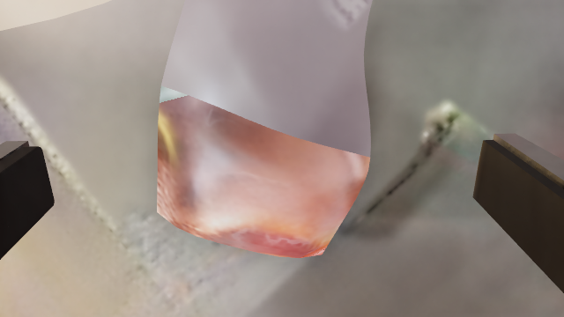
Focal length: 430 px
The sauce sachet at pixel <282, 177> is the target. How far do I shift sideways and vertically to align, in millimeters? Number only. Positive means right and up.
=> (5, -24)
Am I closer to the spot at pixel <492, 117> or to the spot at pixel <263, 153>?
=> spot at pixel <263, 153>
Project the fingertip-to-sauce sachet vector onto the approach axis: how long is it, in millimeters? Number only.
=> 50
